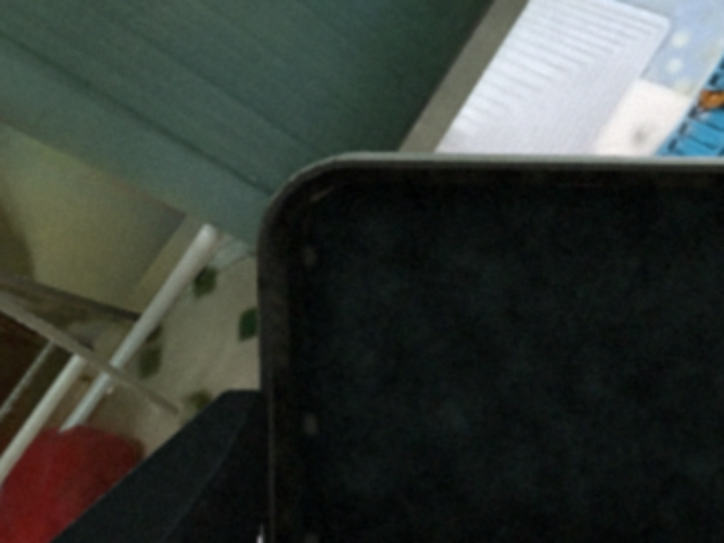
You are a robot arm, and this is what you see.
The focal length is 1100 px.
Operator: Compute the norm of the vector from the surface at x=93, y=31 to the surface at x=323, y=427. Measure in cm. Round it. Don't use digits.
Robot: one hundred twenty-two centimetres
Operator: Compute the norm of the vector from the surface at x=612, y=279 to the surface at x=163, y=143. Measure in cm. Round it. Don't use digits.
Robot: one hundred twenty-nine centimetres
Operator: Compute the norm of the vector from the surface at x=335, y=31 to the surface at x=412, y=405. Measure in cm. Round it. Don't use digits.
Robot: one hundred thirty-five centimetres
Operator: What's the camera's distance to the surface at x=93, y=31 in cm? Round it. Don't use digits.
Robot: one hundred twenty-eight centimetres
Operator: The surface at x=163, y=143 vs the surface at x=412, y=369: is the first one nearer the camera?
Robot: no
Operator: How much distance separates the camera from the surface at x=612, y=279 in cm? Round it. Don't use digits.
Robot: twelve centimetres
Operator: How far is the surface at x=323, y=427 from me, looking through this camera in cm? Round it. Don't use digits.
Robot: thirteen centimetres
